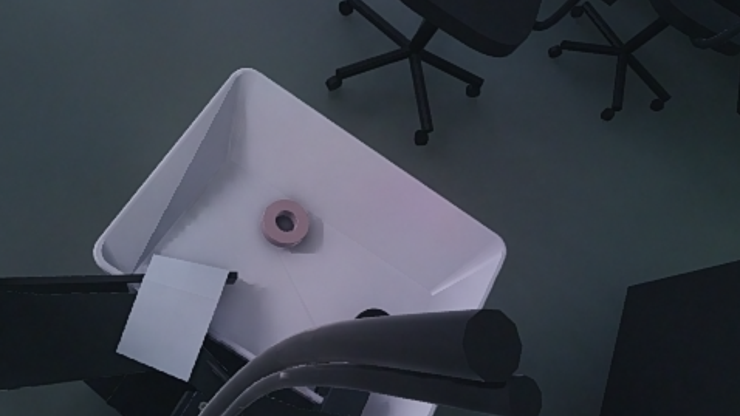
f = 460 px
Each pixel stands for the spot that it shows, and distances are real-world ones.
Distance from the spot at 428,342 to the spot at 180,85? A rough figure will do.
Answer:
151 cm
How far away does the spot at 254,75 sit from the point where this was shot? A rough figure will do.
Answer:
57 cm
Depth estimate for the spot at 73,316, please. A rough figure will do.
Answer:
42 cm
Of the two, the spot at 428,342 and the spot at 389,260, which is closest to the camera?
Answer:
the spot at 428,342
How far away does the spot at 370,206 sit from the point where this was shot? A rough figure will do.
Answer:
61 cm
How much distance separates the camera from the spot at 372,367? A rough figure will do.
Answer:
10 cm
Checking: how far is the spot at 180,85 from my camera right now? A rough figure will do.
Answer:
139 cm
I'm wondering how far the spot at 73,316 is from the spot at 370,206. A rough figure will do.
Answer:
36 cm
